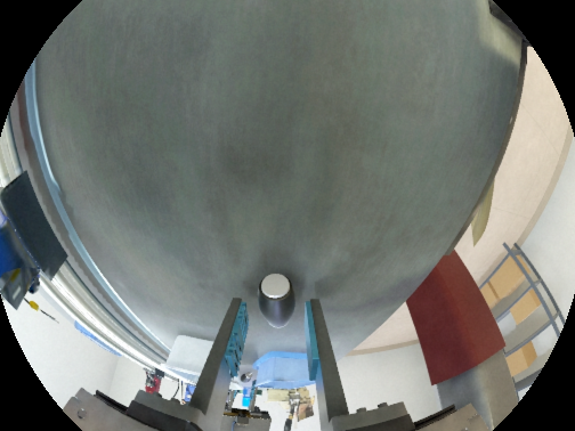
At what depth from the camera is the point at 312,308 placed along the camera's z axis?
0.112m

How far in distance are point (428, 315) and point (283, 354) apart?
32.6cm

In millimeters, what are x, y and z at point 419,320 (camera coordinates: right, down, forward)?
(297, 238, 353)

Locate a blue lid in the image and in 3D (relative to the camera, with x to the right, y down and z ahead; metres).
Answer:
[286, 354], at (-0.001, 0.178, 0.223)

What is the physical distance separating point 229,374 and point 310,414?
0.787 meters

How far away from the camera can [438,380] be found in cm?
23.0

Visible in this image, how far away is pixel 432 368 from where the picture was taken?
259mm

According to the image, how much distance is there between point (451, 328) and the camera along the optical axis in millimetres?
254

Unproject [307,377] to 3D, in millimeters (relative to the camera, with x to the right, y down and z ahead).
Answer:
(26, 208, 204)

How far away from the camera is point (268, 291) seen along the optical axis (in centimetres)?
10.5

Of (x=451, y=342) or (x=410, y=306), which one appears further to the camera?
(x=410, y=306)

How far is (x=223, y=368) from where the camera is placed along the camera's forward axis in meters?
0.072

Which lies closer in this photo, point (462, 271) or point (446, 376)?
point (446, 376)

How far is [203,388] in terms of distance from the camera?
56 millimetres

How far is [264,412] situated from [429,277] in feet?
1.607

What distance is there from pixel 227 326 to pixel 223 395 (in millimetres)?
38

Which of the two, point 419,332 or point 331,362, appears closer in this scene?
point 331,362

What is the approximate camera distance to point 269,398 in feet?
1.769
